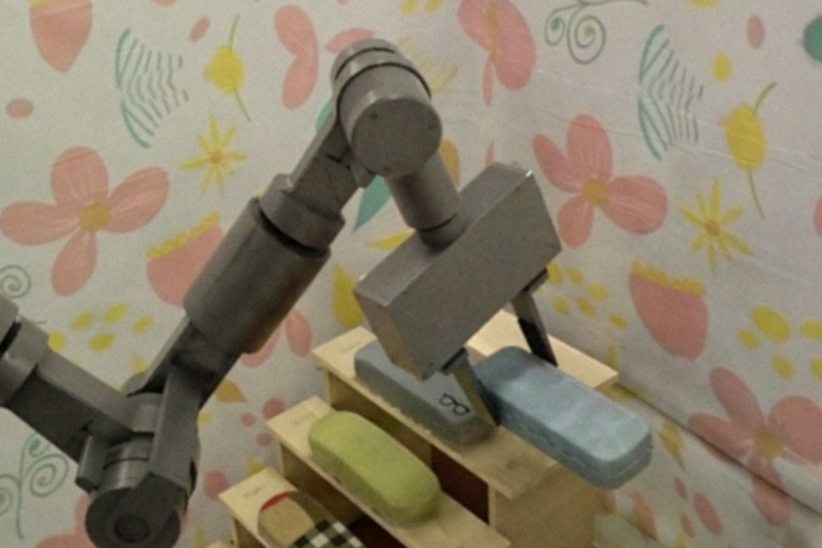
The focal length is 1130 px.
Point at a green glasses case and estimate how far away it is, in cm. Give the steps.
Position in the image: (343, 437)
Opposite edges: (353, 490), (394, 439)
Size in pixels = sqrt((394 - 353)^2 + (490 - 439)^2) = 65 px
True size ≈ 6.4 cm
Distance from the camera = focal length * true size / size in pixels = 1130 * 6.4 / 65 = 111.3 cm
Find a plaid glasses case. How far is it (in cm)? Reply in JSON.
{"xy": [299, 545], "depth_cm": 107.4}
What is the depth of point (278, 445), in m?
1.190
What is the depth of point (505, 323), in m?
1.108
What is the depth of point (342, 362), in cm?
117.9
